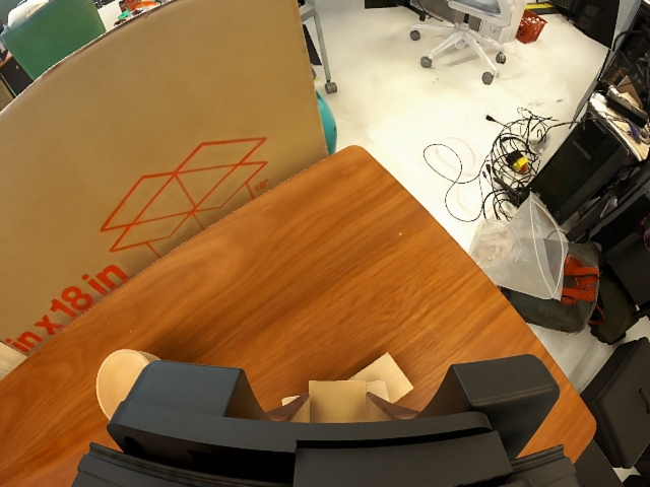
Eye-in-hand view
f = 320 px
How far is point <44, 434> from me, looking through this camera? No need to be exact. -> Approx. 16cm
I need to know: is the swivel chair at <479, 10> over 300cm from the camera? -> No
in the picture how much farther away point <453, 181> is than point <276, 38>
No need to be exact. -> Approx. 97cm
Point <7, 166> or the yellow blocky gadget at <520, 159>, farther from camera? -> The yellow blocky gadget at <520, 159>
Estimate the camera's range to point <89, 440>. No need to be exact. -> Approx. 17cm
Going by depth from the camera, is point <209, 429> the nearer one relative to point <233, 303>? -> Yes
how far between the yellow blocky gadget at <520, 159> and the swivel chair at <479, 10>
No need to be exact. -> Approx. 77cm
